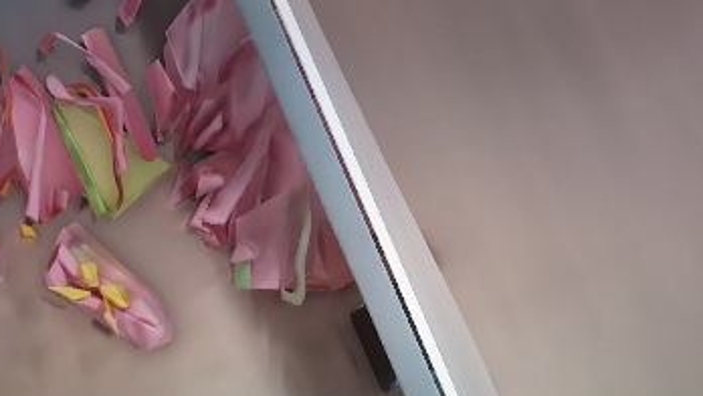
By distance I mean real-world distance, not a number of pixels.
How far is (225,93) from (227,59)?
28 mm

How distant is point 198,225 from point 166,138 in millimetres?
77

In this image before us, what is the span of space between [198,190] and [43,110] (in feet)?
0.464

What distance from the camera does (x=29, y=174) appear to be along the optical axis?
1239 mm

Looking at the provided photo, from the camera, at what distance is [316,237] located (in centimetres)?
122.3

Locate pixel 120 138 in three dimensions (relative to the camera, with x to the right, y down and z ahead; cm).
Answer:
(-18.7, -4.8, 122.2)

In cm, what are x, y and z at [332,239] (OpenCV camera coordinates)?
(-1.6, 3.3, 122.2)

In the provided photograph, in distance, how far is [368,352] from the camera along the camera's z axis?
1.236 meters

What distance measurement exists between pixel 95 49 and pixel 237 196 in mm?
176

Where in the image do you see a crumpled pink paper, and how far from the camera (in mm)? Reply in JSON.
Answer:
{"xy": [247, 102], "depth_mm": 1225}

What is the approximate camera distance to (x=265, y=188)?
48.32 inches

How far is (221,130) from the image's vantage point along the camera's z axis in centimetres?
123.5

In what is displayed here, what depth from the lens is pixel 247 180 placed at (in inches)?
48.05

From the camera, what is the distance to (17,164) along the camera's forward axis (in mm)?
1257

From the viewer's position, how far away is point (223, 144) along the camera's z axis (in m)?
1.235
